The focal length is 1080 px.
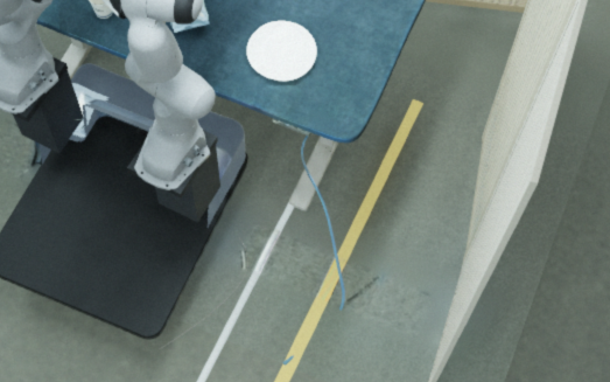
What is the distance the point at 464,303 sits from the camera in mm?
2926

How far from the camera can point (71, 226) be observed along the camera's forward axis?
357.2 cm

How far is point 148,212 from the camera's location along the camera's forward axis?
11.804 ft

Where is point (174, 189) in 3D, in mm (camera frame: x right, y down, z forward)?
(-359, -3, 2996)

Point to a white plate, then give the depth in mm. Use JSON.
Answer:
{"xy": [288, 39], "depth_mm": 3233}

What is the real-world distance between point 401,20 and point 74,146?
3.969 feet

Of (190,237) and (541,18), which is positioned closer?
(541,18)

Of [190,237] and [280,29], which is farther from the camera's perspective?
[190,237]

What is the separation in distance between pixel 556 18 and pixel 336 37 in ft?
2.797

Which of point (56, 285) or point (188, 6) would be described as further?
point (56, 285)

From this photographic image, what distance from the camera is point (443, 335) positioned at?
352.2 centimetres

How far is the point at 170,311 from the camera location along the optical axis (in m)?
3.459

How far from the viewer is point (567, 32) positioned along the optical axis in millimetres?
2299

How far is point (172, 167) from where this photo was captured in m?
2.958

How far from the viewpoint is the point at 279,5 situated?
3.288 metres

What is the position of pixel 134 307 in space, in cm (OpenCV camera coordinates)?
(-53.8, 36.9, 346.0)

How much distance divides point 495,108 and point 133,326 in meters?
1.409

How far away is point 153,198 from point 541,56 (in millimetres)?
1476
